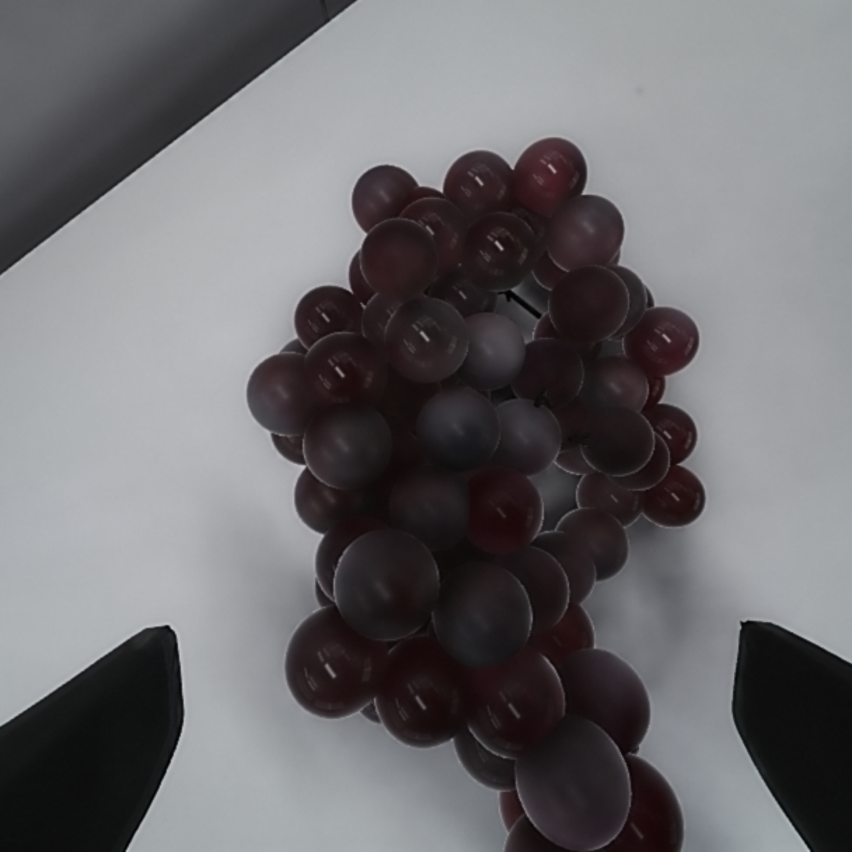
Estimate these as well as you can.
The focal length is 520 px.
The forward distance from the fingertips along the gripper's axis to point [510, 157] is 10.6 centimetres.
In the pointing direction, the distance still to close between the jaws and point [500, 226] is 4.4 centimetres.
For the TCP to aim directly at point [129, 44], the required in-plane correction is 10.0 centimetres to the left and 14.3 centimetres up.
